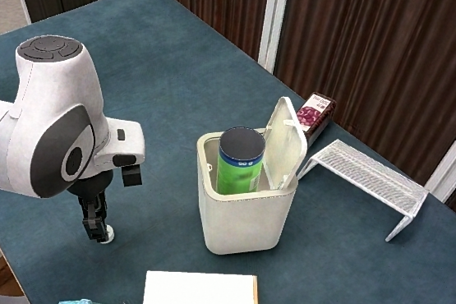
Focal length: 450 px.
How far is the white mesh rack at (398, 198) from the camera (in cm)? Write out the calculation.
Real size ≈ 20.2 cm
Edge pixels: (316, 152), (413, 219)
Apparent size = √((413 - 316)² + (219 - 152)²) = 118 px
Distance = focal length · real size / apparent size = 450 · 20.2 / 118 = 77.0 cm
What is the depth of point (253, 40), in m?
1.235
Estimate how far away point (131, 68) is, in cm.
107.7
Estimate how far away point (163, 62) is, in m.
1.092
